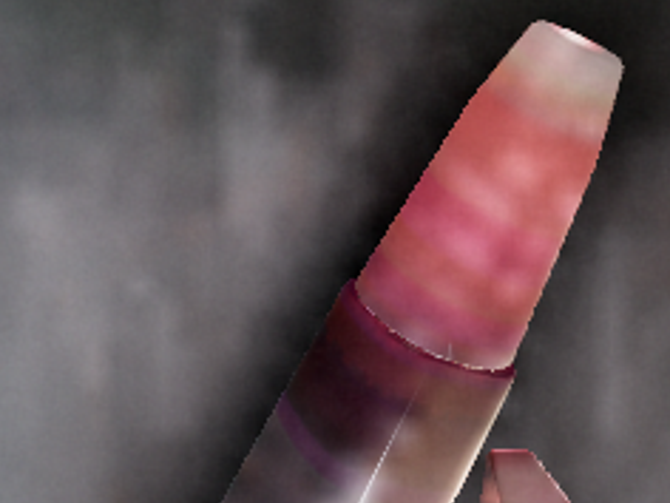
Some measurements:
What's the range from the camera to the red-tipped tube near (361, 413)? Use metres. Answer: 0.146 m
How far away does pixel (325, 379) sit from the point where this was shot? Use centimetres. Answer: 15.1 cm
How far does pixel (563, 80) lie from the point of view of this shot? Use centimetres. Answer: 13.8 cm
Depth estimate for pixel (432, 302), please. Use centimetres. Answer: 14.3 cm
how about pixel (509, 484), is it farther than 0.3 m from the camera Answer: no
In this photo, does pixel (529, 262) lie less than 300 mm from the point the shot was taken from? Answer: yes
